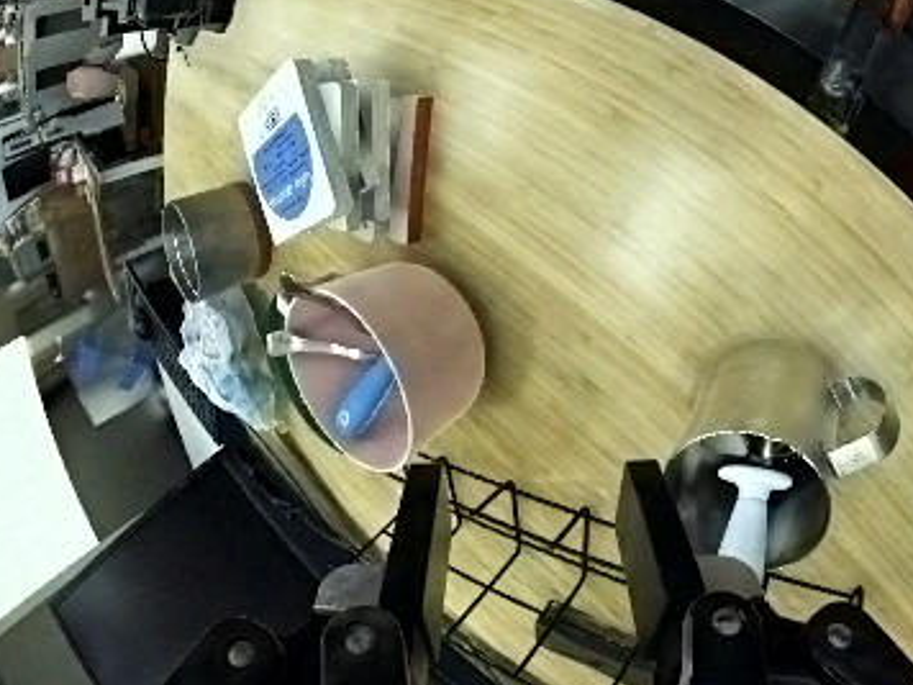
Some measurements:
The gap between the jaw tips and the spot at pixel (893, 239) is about 0.19 meters.
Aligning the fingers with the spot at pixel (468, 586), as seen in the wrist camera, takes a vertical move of 0.37 meters down.
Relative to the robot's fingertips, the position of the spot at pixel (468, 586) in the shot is lower.
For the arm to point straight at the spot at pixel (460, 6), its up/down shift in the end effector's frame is 0.16 meters up.
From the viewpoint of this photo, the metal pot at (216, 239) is 0.36 meters away.
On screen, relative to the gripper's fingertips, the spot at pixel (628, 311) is higher.
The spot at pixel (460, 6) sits 0.26 meters from the gripper's fingertips.
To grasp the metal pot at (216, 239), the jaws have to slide left.
